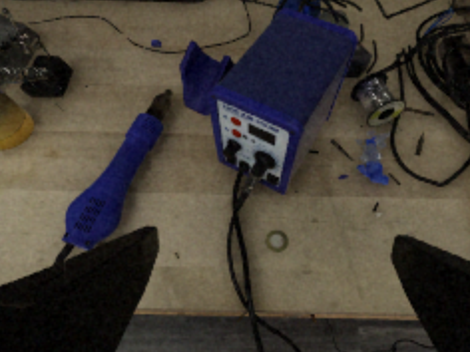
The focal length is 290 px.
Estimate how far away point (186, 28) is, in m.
0.526
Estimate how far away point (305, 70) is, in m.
0.286
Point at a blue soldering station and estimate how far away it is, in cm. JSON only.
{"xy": [295, 46], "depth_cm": 30.2}
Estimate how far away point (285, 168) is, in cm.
31.5
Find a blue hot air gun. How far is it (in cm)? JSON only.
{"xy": [108, 193], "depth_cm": 33.6}
